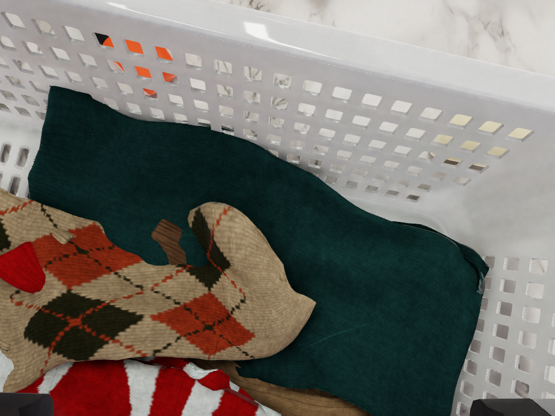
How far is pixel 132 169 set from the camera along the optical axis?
0.693 feet

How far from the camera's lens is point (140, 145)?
204mm

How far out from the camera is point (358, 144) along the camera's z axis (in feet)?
0.597

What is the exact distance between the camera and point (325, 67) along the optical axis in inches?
5.57

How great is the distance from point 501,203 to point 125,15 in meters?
0.165

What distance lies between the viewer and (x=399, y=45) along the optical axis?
0.139m

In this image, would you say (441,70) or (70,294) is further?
(70,294)

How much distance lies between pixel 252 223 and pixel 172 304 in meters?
0.051

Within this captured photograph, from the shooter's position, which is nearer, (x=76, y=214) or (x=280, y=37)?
(x=280, y=37)

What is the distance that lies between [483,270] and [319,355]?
0.084 m

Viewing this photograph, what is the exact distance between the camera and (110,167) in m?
0.211

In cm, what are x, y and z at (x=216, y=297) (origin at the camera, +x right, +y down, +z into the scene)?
(-2.8, 4.2, 20.6)

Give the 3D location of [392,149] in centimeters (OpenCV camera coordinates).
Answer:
(4.7, -2.4, 18.0)

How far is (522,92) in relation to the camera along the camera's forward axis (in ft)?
0.452

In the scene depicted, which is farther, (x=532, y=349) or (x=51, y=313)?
(x=51, y=313)

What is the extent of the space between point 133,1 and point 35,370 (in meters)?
0.161

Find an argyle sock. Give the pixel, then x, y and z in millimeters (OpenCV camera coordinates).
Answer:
(249, 292), at (-12, 38, 197)

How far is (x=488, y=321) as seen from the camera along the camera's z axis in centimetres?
19.4
